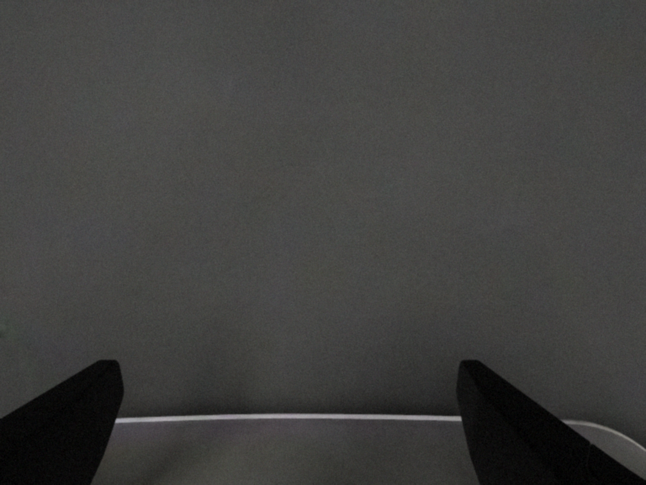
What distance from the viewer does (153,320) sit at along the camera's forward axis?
17.8 cm

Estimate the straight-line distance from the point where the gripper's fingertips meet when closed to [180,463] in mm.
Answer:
52

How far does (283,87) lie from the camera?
0.611ft

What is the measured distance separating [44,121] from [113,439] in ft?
0.39

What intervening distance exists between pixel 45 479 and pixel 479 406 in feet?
0.27

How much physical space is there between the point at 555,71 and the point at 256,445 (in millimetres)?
173

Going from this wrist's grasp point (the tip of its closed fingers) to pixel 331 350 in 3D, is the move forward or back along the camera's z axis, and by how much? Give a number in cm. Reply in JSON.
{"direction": "forward", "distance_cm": 6.0}

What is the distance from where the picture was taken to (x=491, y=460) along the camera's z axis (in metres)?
0.10

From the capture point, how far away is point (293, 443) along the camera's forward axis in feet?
0.50

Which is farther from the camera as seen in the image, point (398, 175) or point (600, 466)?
point (398, 175)

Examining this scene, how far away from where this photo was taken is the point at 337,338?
177mm

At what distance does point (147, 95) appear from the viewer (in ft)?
0.61

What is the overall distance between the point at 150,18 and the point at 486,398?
0.587ft

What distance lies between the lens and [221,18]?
189 millimetres

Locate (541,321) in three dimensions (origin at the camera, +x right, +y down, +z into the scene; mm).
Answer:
(80, 29, 178)

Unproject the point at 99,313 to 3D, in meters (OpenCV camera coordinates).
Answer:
(-0.081, 0.026, 0.178)

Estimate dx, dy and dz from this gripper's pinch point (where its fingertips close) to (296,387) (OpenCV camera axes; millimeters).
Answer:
(-2, 20, 59)

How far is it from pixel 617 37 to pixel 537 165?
0.06 metres

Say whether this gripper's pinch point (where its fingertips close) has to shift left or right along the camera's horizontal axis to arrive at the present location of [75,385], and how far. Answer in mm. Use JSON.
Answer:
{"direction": "left", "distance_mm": 43}

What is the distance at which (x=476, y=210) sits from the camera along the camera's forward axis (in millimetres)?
182

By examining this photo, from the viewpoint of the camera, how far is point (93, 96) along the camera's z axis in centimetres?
18.6

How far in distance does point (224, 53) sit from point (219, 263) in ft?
0.26

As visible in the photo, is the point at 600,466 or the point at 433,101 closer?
the point at 600,466

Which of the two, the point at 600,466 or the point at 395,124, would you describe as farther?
the point at 395,124

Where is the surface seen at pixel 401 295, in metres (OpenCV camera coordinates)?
(0.029, 0.020, 0.179)
